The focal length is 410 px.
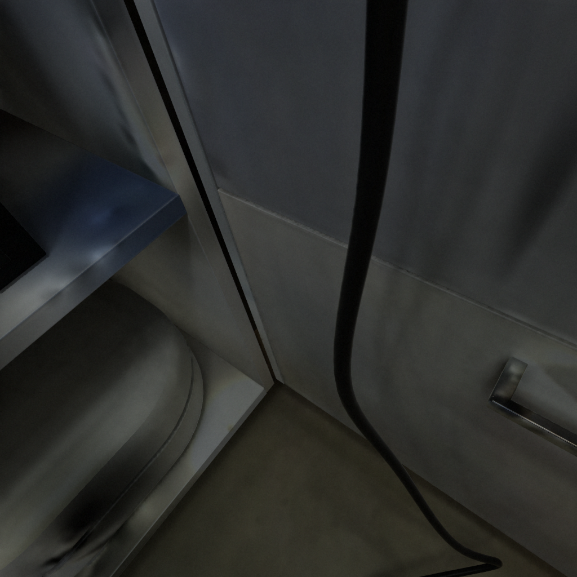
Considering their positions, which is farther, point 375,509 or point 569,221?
point 375,509

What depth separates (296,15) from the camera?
17.8cm

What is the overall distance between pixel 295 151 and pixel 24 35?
0.764 feet

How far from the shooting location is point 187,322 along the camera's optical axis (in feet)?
2.093

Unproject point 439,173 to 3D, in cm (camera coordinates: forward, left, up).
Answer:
(18.8, -7.0, 5.3)

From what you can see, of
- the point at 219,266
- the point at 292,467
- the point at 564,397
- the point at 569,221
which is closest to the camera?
the point at 569,221

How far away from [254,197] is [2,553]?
16.94 inches

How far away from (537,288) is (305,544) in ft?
1.845

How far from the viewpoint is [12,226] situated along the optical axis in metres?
0.270

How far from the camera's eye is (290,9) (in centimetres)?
17.8

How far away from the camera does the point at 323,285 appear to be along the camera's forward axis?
33.0 cm

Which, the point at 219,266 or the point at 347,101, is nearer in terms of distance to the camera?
the point at 347,101

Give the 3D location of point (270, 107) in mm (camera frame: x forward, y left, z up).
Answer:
(228, 10, 101)

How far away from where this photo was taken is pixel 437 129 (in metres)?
0.174

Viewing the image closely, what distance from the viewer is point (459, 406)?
1.076 ft

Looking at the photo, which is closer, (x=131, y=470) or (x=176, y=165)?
(x=176, y=165)

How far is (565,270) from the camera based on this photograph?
0.182 metres

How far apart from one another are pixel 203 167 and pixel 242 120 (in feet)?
0.262

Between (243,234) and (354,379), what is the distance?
0.636ft

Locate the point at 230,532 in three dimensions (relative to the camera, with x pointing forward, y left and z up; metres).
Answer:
(0.627, 0.090, -0.374)

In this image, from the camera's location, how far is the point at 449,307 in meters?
0.249

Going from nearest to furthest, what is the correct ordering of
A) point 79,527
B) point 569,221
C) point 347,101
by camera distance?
1. point 569,221
2. point 347,101
3. point 79,527

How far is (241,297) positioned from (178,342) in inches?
14.15
